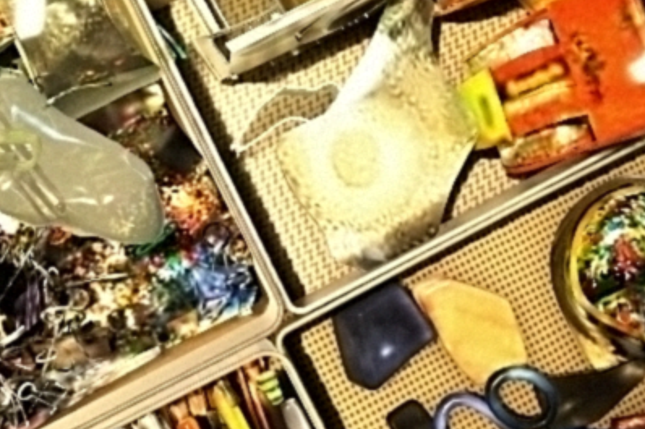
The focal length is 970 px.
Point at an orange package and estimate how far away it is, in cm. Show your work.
Position in the image: (533, 78)
Endpoints: (537, 11), (583, 152)
Size in pixels = √((583 − 537)² + (152 − 11)²) = 148 px
Actual size ≈ 5.9 cm
Distance = focal length × actual size ÷ size in pixels = 970 × 5.9 ÷ 148 = 38.7 cm
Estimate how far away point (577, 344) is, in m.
0.440
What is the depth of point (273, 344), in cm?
42.3
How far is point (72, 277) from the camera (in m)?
0.398
